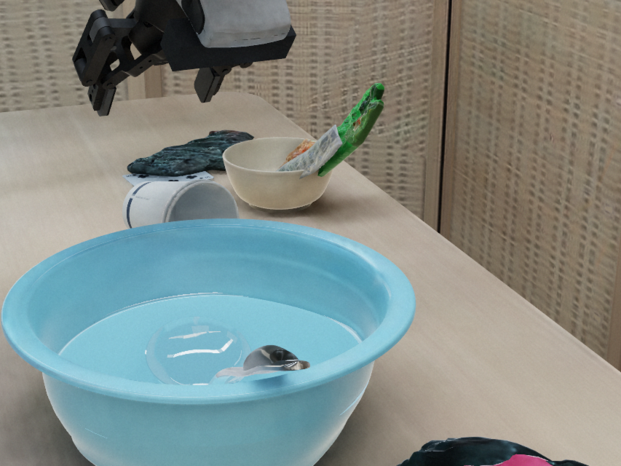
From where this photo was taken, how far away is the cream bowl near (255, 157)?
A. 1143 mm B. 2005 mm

A

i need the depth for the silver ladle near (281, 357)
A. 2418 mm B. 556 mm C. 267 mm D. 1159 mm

B

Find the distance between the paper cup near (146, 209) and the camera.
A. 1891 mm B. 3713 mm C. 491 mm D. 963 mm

D

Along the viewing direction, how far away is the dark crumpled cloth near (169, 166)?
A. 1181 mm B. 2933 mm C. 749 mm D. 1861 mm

A

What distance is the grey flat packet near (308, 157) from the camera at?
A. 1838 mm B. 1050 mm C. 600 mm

B

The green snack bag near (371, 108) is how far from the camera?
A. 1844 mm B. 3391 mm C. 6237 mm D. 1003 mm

D

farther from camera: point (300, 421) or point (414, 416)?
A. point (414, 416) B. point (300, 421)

A

